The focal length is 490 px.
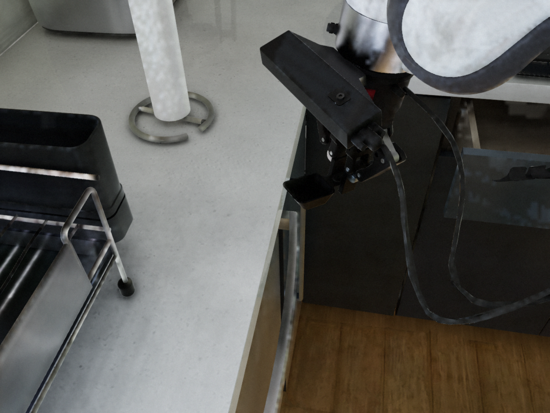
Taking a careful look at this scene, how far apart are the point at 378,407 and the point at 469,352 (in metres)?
0.345

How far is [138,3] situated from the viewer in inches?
26.46

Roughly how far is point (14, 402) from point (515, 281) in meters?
1.218

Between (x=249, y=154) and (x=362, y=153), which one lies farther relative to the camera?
(x=249, y=154)

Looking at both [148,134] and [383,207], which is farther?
[383,207]

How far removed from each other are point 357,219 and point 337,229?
65mm

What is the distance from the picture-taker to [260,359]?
0.824 meters

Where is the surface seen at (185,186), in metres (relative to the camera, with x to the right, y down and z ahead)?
(-0.128, -0.029, 0.712)

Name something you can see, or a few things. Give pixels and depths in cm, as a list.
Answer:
- black scoop (313, 194): 60.0 cm
- white paper towel roll (165, 105): 78.4 cm
- metal paper towel holder (171, 139): 77.5 cm

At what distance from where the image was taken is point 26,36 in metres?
1.057

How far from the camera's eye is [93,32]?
3.400 feet

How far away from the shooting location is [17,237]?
565 mm

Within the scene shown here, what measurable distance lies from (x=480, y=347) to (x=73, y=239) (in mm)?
1351

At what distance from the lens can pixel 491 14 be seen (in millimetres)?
280

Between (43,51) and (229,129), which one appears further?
(43,51)

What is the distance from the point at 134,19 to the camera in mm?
695

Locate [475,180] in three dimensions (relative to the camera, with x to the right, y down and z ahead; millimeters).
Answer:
(342, -45, 845)

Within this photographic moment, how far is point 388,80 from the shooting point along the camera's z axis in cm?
45.7
